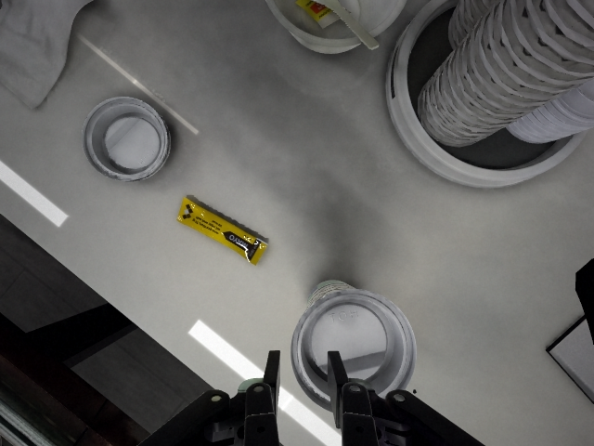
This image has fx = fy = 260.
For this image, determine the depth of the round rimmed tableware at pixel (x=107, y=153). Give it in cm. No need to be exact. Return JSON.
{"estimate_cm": 30}
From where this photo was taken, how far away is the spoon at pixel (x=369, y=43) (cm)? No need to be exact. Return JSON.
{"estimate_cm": 25}
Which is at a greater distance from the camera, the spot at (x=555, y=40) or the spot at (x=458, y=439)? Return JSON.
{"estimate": "spot at (x=555, y=40)"}
